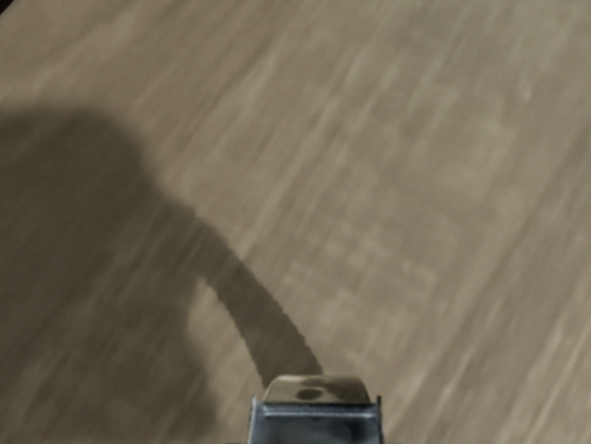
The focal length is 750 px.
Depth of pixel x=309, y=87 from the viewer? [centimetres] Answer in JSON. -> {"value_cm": 22.9}
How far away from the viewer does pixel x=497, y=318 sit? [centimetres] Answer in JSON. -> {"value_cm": 20.0}
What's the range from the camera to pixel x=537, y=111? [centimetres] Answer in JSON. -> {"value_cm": 22.3}
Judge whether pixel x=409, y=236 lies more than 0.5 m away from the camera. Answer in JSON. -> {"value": false}
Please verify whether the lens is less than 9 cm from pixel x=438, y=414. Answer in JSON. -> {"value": false}
